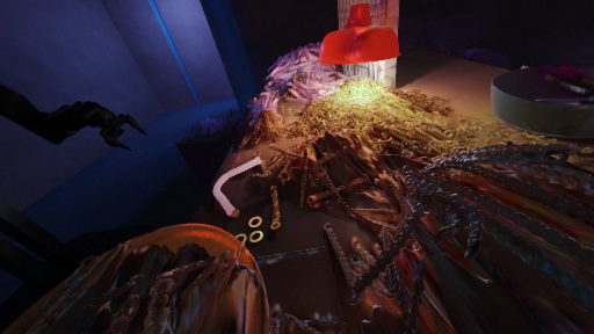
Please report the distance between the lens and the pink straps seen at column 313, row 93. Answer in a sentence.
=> The pink straps seen at column 313, row 93 sits 102.8 cm from the camera.
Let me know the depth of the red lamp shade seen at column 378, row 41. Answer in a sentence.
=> The red lamp shade seen at column 378, row 41 appears at a camera distance of 61.7 cm.
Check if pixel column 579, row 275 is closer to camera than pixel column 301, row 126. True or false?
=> True.
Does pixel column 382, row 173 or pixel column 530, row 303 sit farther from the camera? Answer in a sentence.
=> Between pixel column 382, row 173 and pixel column 530, row 303, the more distant from the lens is pixel column 382, row 173.
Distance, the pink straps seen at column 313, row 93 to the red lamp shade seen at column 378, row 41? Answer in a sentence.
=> From the pink straps seen at column 313, row 93 to the red lamp shade seen at column 378, row 41 it is 44.1 cm.
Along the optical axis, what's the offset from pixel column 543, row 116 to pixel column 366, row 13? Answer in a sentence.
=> Pixel column 366, row 13 sits deeper in the scene than pixel column 543, row 116, by 18.0 cm.
